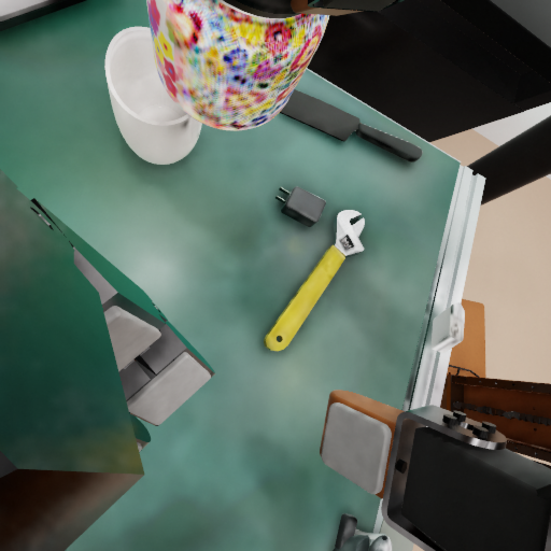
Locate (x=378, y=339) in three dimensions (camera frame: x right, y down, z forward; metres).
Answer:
(0.122, 0.076, 0.409)

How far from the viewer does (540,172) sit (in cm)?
66.8

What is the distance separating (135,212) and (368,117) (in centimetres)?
33.6

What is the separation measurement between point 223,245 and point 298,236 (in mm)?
90

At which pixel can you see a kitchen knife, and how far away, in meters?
(300,104), 0.434 meters

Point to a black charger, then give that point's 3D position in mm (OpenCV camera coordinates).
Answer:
[309,209], at (39, -76, 392)

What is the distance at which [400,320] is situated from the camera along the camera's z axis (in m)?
0.424

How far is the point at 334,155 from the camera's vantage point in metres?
0.444

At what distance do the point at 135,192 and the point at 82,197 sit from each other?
1.94 inches

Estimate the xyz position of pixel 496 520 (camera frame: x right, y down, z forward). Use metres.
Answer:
(0.056, 0.062, 0.086)

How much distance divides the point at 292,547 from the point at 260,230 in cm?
32.2

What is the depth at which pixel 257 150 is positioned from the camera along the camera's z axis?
411mm

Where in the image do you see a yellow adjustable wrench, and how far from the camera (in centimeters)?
(304, 297), 38.1 centimeters

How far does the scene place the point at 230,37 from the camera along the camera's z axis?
0.185 metres

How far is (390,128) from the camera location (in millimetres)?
482

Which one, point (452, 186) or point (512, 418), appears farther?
point (512, 418)

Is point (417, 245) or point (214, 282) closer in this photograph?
point (214, 282)

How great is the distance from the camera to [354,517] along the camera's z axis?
1.141 ft

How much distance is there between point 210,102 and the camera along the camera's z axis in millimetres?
233
